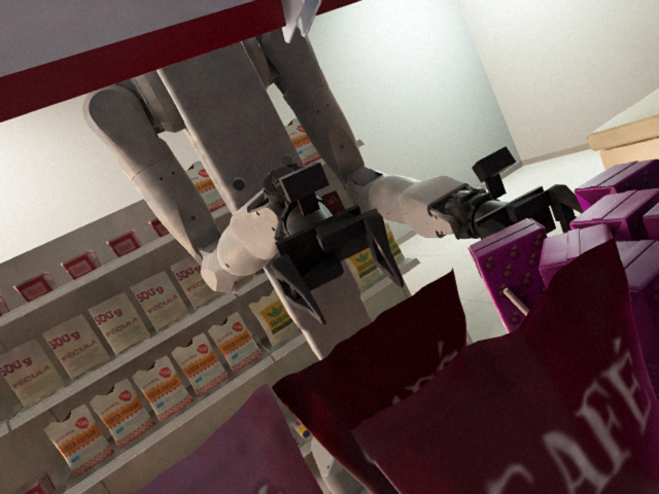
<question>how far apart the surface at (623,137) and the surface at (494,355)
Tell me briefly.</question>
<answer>Around 3.7 ft, point to point.</answer>
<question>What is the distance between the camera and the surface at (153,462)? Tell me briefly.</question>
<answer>Estimated at 5.8 ft.</answer>
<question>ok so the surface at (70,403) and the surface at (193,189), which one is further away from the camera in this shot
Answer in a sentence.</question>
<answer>It's the surface at (70,403).</answer>
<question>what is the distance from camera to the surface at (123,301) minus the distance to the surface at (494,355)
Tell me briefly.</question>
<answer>Close to 4.6 ft.</answer>
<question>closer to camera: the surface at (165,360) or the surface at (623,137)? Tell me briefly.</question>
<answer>Closer: the surface at (623,137)</answer>
